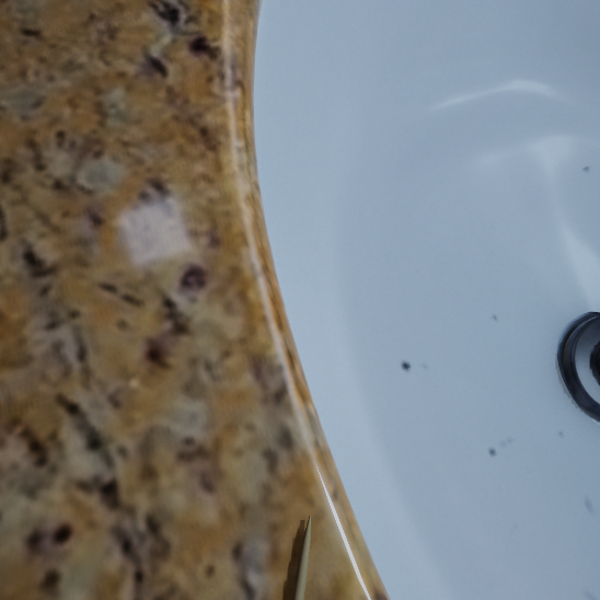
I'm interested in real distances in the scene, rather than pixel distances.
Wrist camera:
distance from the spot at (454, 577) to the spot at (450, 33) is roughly 0.224 m
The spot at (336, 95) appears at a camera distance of 0.254 m.
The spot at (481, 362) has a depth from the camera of 0.283 m.
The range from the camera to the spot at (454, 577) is 0.228 m.
